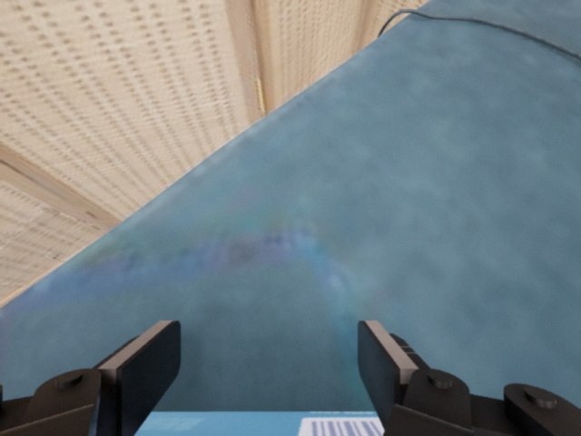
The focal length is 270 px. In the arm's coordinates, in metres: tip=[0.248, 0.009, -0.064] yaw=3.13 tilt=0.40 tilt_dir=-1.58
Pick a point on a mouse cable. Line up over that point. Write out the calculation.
Mouse cable: pixel (572, 54)
Spot straight below the gripper: (271, 342)
Error right in the picture ≈ 0.206 m
Error up in the picture ≈ 0.183 m
Picture right, in the arm's axes = (cos(yaw), sin(yaw)) = (cos(3.13), sin(3.13)) = (-1.000, 0.012)
Picture up, in the arm's axes = (-sin(yaw), cos(yaw)) = (-0.012, -1.000)
Move = error right * picture right + error up * picture up = 0.206 * (-1.000, 0.012) + 0.183 * (-0.012, -1.000) = (-0.208, -0.181) m
New position = tip + move = (0.248, 0.009) + (-0.208, -0.181) = (0.040, -0.172) m
Length of the move = sqrt((-0.208)^2 + (-0.181)^2) = 0.276 m
Lined up to begin with (within 0.02 m)? 0.276 >= 0.02, so no
